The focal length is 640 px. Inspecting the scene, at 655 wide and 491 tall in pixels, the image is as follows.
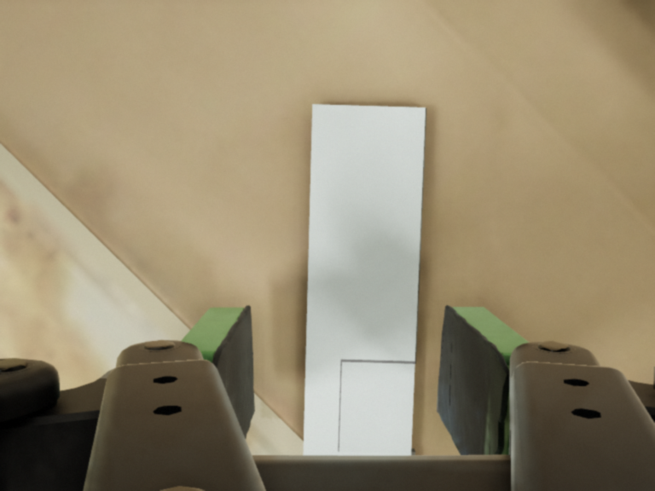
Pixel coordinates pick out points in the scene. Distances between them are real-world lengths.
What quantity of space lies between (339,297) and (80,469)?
0.238ft

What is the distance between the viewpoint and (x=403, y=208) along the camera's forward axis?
0.468 feet

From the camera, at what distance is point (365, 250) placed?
14.3 cm

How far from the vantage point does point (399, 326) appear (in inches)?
5.70

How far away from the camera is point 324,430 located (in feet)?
0.482

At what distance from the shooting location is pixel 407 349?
145 mm

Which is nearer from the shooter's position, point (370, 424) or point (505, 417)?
point (505, 417)

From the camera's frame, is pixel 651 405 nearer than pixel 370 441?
Yes

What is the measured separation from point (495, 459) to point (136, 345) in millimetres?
55

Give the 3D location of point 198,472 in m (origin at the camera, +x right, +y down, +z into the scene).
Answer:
(-0.009, 0.015, 0.042)

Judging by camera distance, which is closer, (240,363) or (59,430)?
(59,430)

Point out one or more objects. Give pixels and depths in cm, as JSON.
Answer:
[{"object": "white strip", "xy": [383, 293], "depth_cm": 14.4}]

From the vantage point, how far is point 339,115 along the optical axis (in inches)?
5.54

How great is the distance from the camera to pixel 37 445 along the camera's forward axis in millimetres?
81

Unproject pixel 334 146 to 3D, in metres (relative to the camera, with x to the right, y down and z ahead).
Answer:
(0.002, -0.022, 0.141)

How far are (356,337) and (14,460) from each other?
3.14 inches

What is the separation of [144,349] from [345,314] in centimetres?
6.3

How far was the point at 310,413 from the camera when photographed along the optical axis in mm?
147
